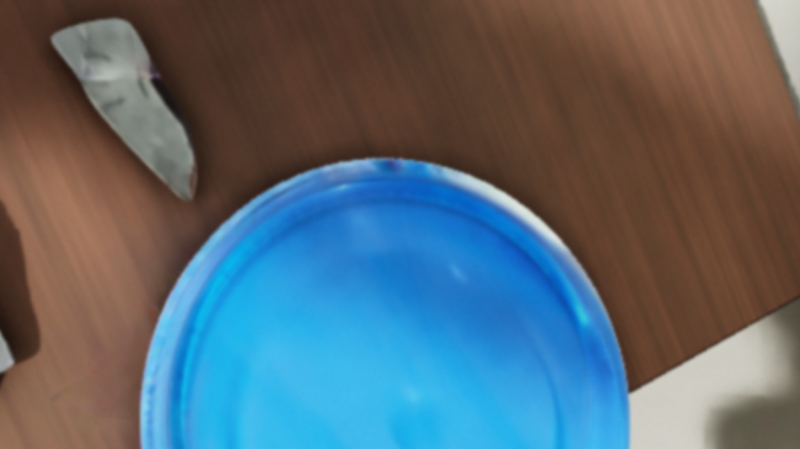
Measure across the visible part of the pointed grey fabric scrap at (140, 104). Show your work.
Physical size ≈ 2.3 cm
Opposite edges: (110, 125), (166, 87)
Size in the image = √((166 − 110)² + (125 − 87)²) = 68 px
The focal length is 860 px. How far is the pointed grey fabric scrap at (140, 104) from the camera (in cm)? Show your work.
Depth = focal length × physical size / size in the image = 860 × 2.3 / 68 = 29.1 cm
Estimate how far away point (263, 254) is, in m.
0.303
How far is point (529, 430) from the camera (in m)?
0.344
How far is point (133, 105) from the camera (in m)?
0.288
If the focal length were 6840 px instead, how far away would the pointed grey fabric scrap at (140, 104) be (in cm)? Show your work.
Depth = focal length × physical size / size in the image = 6840 × 2.3 / 68 = 231.4 cm
